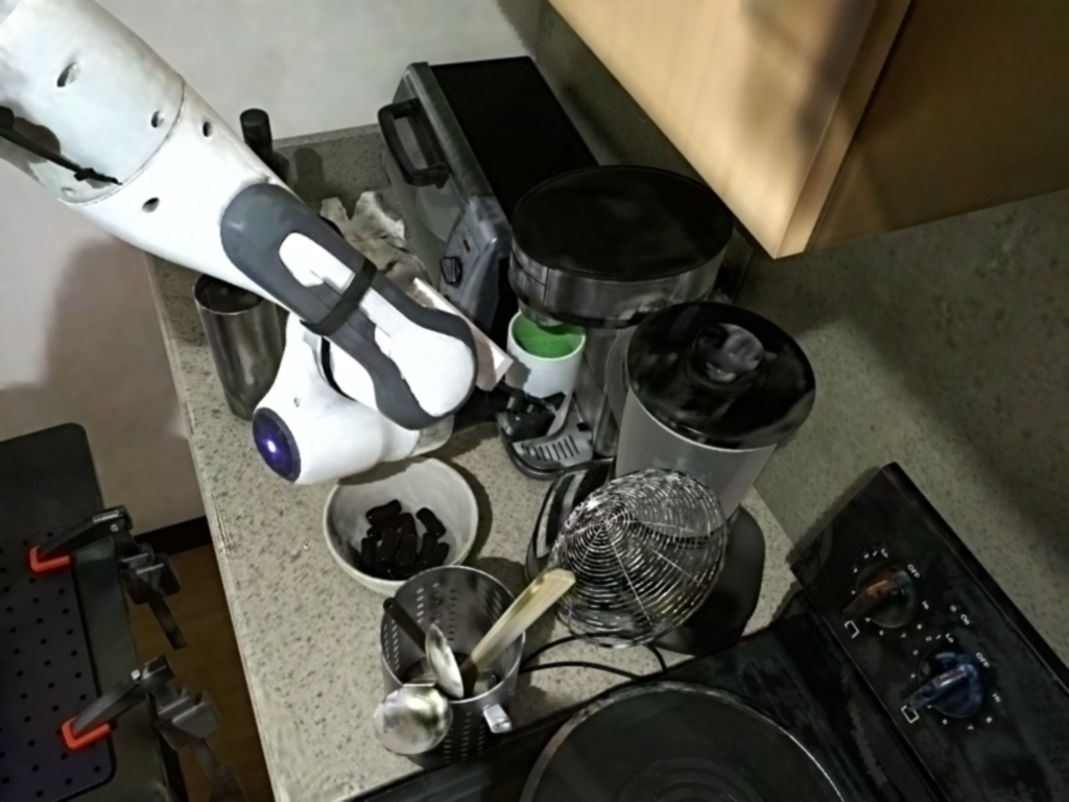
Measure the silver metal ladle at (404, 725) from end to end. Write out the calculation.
True size ≈ 5.8 cm
Edges: (380, 742), (446, 698)
Apparent size = √((446 - 380)² + (742 - 698)²) = 79 px
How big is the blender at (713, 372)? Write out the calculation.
True size ≈ 15.2 cm
Edges: (628, 344), (813, 406)
Apparent size = √((813 - 628)² + (406 - 344)²) = 195 px
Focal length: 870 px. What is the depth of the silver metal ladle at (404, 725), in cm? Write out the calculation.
Depth = focal length × true size / apparent size = 870 × 5.8 / 79 = 63.9 cm
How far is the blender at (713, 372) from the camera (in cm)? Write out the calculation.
Depth = focal length × true size / apparent size = 870 × 15.2 / 195 = 67.8 cm
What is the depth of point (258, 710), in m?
0.831
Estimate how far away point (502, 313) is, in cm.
106.4
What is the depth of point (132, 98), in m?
0.503
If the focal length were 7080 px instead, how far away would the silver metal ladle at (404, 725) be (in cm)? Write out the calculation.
Depth = focal length × true size / apparent size = 7080 × 5.8 / 79 = 519.8 cm
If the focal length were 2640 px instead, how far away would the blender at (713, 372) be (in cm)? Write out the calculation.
Depth = focal length × true size / apparent size = 2640 × 15.2 / 195 = 205.8 cm
